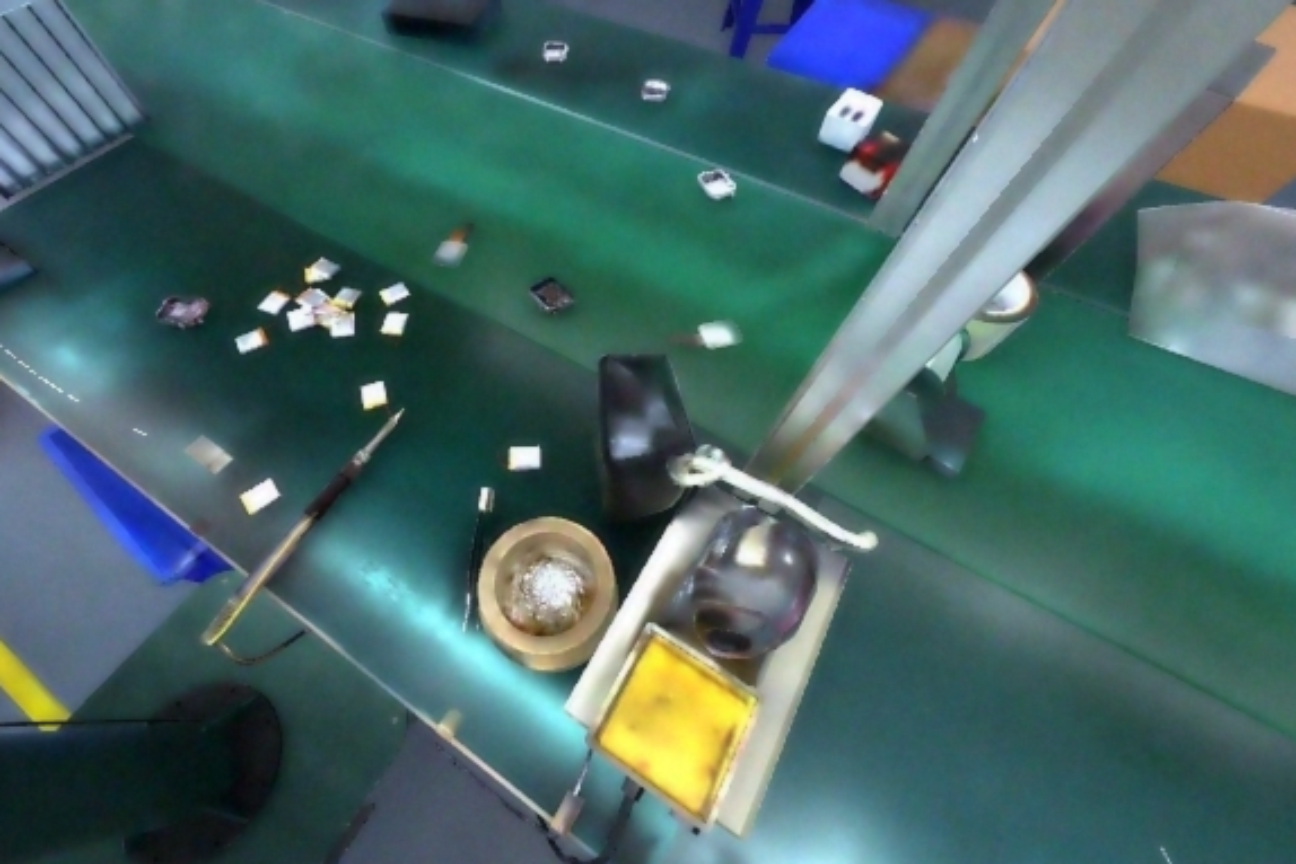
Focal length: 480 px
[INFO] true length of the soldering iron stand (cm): 15
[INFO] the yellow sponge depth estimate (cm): 24
